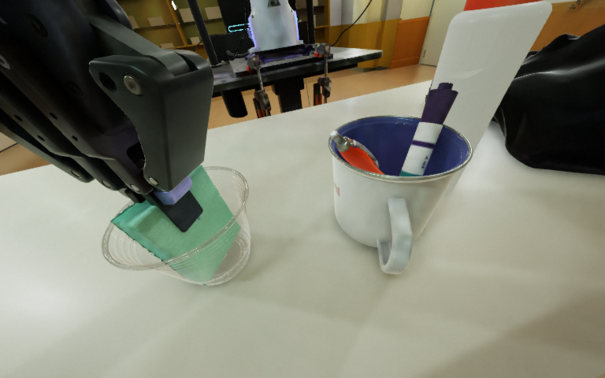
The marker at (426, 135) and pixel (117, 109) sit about 184 millimetres from each other.
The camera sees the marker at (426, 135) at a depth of 143 millimetres.
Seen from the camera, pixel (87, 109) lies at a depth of 71 millimetres.
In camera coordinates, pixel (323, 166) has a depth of 279 millimetres.
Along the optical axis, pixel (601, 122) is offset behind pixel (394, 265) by 79 millimetres.
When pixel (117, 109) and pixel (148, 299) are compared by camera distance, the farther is pixel (148, 299).
